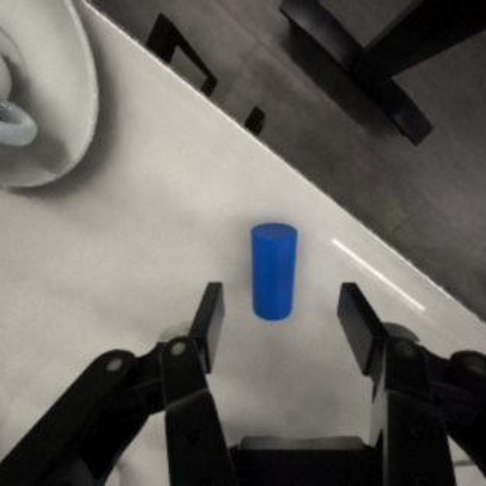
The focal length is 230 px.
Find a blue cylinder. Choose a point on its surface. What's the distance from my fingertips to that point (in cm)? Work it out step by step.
Where the fingertips would meet: pixel (280, 293), depth ≈ 12.8 cm
Blue cylinder: pixel (271, 278), depth ≈ 14.2 cm
Ahead = object depth - fingertip depth = 14.2 - 12.8 = 1.4 cm
Right of the fingertips ≈ -0.5 cm
Down from the fingertips ≈ -0.5 cm
Straight-line distance = √(ahead² + right² + down²) = √(1.4² + (-0.5)² + (-0.5)²) = 1.6 cm
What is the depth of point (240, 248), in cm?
16.6
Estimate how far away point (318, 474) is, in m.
0.050
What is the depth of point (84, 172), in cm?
14.6
